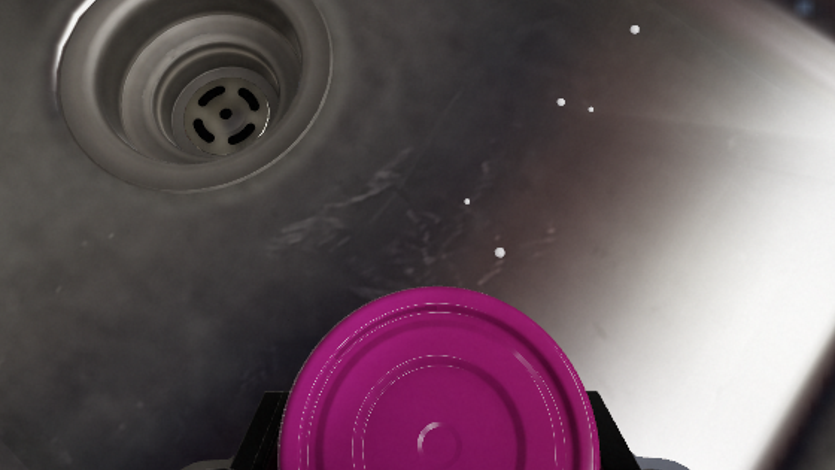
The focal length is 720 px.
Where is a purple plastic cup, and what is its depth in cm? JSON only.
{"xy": [422, 427], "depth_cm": 12.9}
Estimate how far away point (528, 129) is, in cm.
28.2
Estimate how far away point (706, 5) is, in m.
0.298
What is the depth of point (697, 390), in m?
0.243
